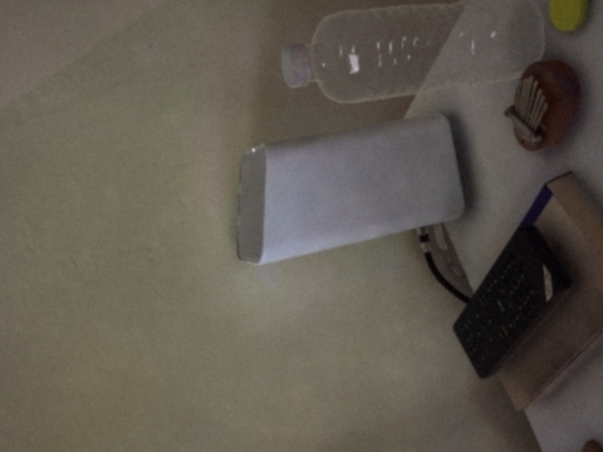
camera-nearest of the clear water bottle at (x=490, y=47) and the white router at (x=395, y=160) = clear water bottle
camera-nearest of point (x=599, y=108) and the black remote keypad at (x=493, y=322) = point (x=599, y=108)
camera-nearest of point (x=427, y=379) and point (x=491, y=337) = point (x=491, y=337)
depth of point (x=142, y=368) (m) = 0.625
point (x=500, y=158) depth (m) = 0.581
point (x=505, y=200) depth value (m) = 0.586
